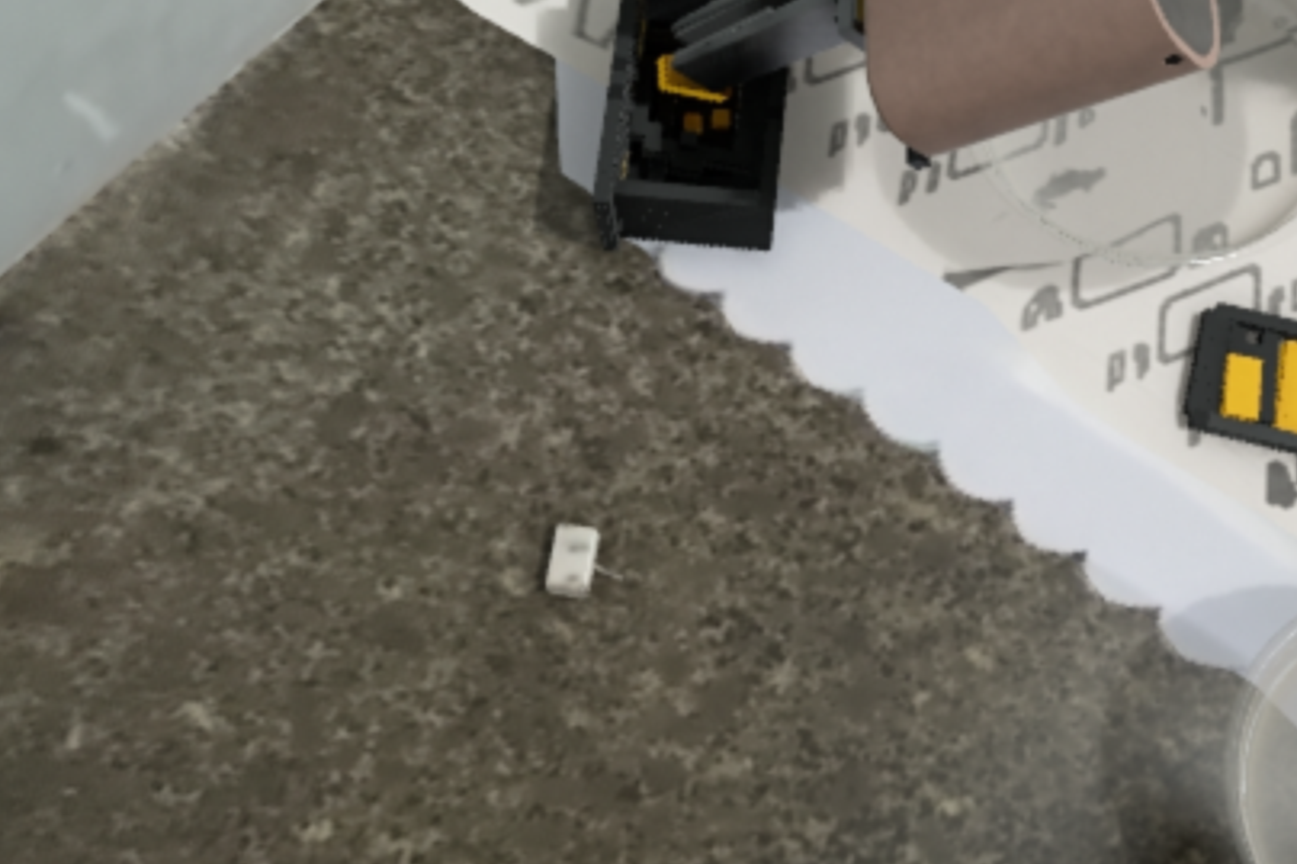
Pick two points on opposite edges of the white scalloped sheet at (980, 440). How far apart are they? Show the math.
Physical span: about 6.3 cm
Edge pixels: (949, 484), (1037, 363)
Span in pixels = sqrt((1037 - 949)^2 + (484 - 363)^2) = 150 px
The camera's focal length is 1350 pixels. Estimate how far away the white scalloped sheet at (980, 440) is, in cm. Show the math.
Distance = focal length * physical span / span in pixels = 1350 * 6.3 / 150 = 56.7 cm
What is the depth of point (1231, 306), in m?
0.550
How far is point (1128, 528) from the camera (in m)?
0.529
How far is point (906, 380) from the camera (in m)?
0.550
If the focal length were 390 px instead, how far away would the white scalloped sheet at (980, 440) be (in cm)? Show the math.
Distance = focal length * physical span / span in pixels = 390 * 6.3 / 150 = 16.4 cm
